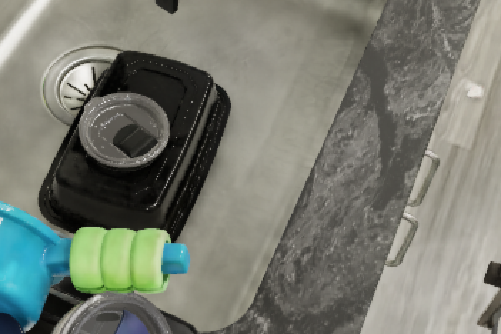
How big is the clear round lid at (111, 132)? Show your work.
Real size ≈ 8.8 cm
Opposite edges: (78, 132), (169, 132)
Apparent size = 169 - 78 = 91 px
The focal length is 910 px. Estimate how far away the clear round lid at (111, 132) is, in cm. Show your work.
Distance = focal length · real size / apparent size = 910 · 8.8 / 91 = 88.0 cm
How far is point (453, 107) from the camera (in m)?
1.930
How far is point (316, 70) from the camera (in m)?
1.038
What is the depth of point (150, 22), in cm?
106.6
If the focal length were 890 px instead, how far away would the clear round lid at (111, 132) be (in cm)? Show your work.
Distance = focal length · real size / apparent size = 890 · 8.8 / 91 = 86.1 cm
